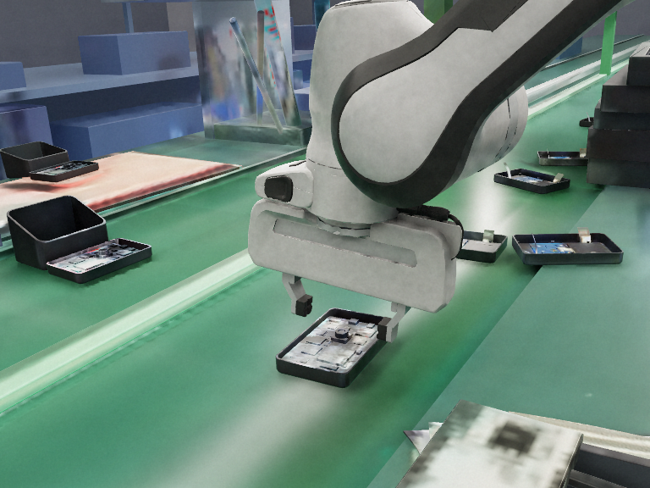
[request] What's the additional depth of the black open container at (67, 214) compared with pixel (286, 422)?
[reply] 44.4 centimeters
[request] Is pixel (499, 34) at less than 30 centimeters from the camera? True or false?
[reply] False
[request] Can you tell how far pixel (71, 445) is from the camera?
[reply] 52.3 centimeters
[request] Identify the one closer to the camera: pixel (561, 138) or pixel (432, 124).
[reply] Pixel (432, 124)
